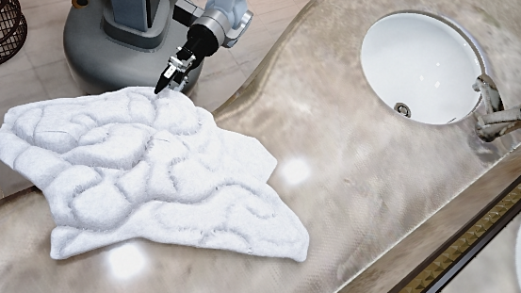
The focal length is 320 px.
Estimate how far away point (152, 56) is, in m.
1.25
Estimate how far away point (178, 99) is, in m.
0.62
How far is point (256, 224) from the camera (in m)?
0.56
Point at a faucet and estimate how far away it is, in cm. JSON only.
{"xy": [502, 124], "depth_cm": 77.2}
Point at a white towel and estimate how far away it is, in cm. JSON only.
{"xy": [159, 188], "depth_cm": 49.9}
